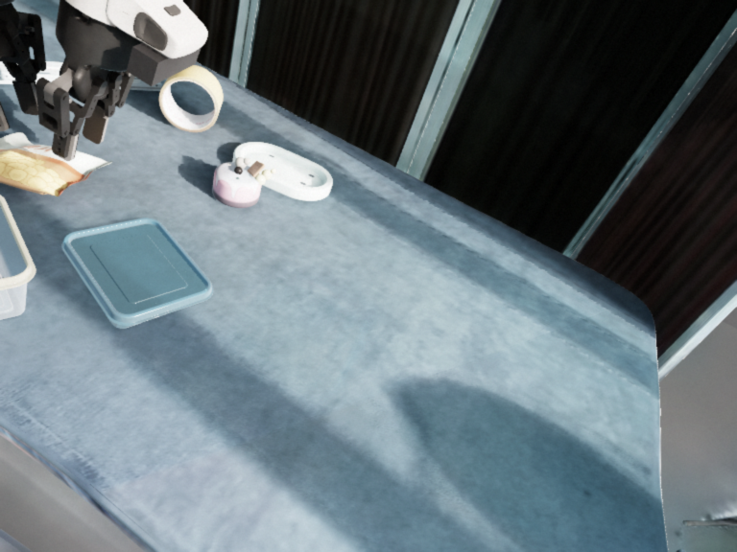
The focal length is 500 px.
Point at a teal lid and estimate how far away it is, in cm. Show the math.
Position in the image: (163, 274)
Edge pixels: (93, 296), (176, 241)
Span in the image = √((176 - 93)² + (296 - 241)²) = 100 px
Actual span ≈ 11.4 cm
Distance from the camera = focal length · actual span / span in the image = 500 · 11.4 / 100 = 57.0 cm
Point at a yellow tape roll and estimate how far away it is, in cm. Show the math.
Position in the image: (212, 82)
Edge pixels: (177, 127), (206, 69)
Span in the image = √((206 - 177)² + (127 - 69)²) = 65 px
Actual span ≈ 10.2 cm
Distance from the camera = focal length · actual span / span in the image = 500 · 10.2 / 65 = 78.5 cm
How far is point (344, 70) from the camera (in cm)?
102.0
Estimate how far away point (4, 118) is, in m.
0.541
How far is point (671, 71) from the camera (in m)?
0.957
